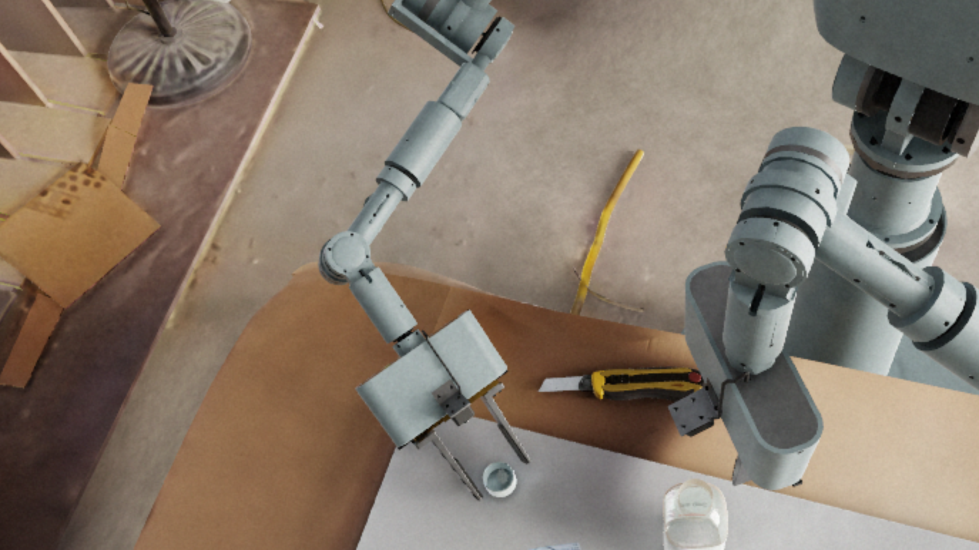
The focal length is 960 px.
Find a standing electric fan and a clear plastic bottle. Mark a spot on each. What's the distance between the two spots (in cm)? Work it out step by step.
Standing electric fan: at (203, 60), depth ≈ 268.5 cm
Clear plastic bottle: at (696, 540), depth ≈ 94.1 cm
Difference across the image ≈ 134.7 cm
Depth difference = 268.5 - 94.1 = 174.4 cm
Distance = sqrt(difference across the image^2 + depth difference^2) = sqrt(134.7^2 + 174.4^2) = 220.4 cm
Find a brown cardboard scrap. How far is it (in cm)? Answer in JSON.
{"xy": [109, 222], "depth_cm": 246.7}
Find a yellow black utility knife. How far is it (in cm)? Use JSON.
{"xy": [603, 382], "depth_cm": 119.1}
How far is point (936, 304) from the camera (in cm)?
59.0
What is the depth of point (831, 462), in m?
1.118
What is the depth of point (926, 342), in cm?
62.0
